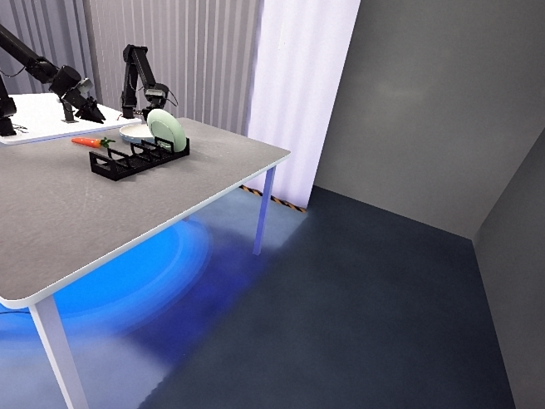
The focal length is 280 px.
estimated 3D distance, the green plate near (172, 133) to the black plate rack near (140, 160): 0.170 m
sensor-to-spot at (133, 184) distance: 0.999 m
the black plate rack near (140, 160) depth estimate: 1.167 m
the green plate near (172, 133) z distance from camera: 1.183 m
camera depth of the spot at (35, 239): 0.682 m
